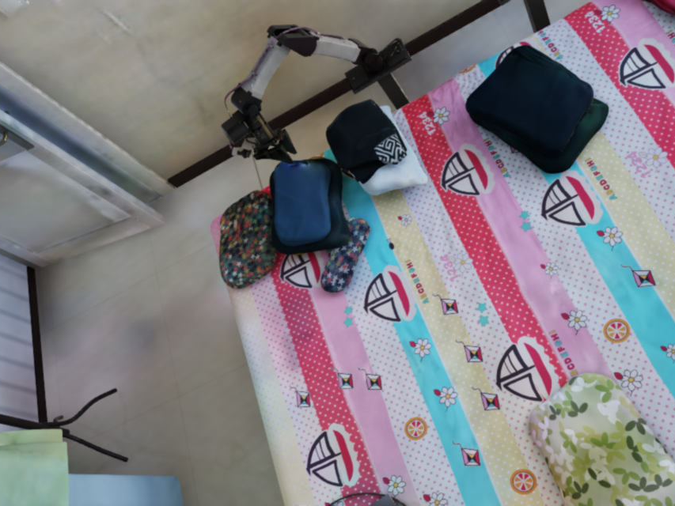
How much distance separates the camera from the flowered blouse at (x=237, y=240)? Measure in m. Reply in plain English.

Its depth is about 2.47 m.

Where along the depth axis is the folded blue jeans at (x=290, y=219), counting from the camera? Measure in m. Reply in plain English.

About 2.33 m.

Give me the range from the camera to the dark floral garment at (x=336, y=274). Measure in m. Reply in plain English.

The dark floral garment at (x=336, y=274) sits about 2.27 m away.

